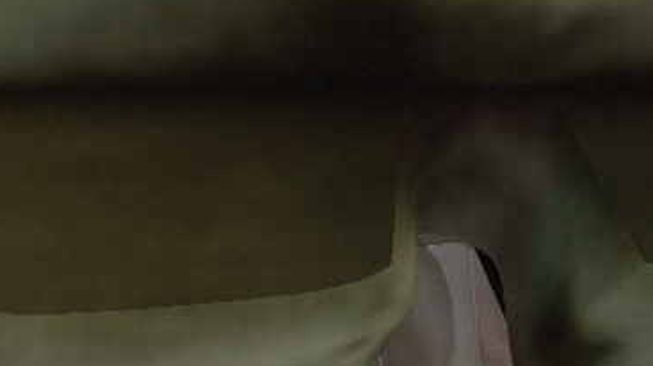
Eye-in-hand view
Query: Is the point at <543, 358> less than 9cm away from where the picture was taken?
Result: no
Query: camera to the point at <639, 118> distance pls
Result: 12.4cm
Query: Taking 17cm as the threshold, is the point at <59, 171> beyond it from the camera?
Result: no
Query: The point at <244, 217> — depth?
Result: 10.8cm
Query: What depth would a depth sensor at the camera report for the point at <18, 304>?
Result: 9.8cm
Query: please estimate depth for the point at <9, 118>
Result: 11.0cm
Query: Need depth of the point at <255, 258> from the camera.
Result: 10.5cm
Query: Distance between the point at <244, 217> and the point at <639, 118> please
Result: 4.9cm
